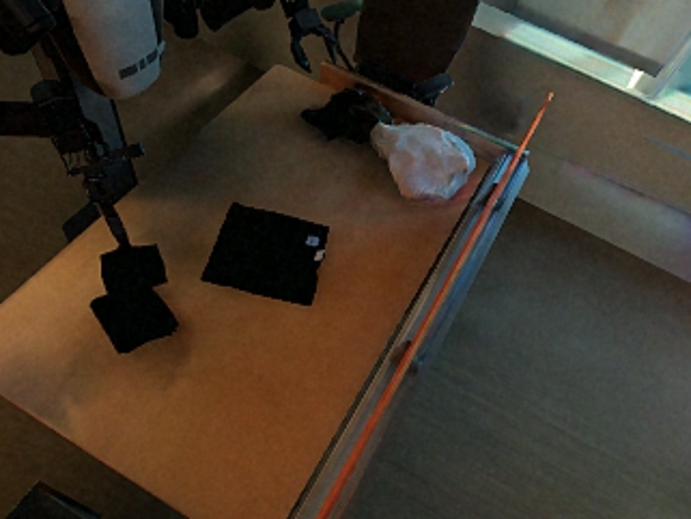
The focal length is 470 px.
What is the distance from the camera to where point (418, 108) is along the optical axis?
1850 mm

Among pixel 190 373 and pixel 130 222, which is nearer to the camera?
pixel 190 373

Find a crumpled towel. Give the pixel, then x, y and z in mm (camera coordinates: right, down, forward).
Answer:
(440, 171), at (304, -254, 1639)

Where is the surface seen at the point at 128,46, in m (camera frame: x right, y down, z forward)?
(-0.511, -0.472, 1.206)

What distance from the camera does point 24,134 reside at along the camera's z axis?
1125 millimetres

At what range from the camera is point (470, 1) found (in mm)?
1978

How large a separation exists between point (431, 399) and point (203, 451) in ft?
3.94

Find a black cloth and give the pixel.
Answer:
(274, 255)

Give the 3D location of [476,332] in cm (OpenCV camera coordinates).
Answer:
(61.8, 37.8, 223.8)

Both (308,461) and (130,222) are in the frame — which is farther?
(130,222)

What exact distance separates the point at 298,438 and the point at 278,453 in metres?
0.06

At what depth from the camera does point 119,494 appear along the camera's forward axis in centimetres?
154.7

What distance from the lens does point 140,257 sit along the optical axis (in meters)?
1.14

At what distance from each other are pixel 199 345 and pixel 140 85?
68.4 cm

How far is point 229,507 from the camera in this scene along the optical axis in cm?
95.1

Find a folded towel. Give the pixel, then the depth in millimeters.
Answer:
(151, 268), 1128 millimeters

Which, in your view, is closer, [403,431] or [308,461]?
[308,461]

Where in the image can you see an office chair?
[418, 5]

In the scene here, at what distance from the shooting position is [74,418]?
1.02 metres

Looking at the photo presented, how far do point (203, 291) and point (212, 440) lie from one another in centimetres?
42.3

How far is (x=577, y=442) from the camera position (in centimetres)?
195.9
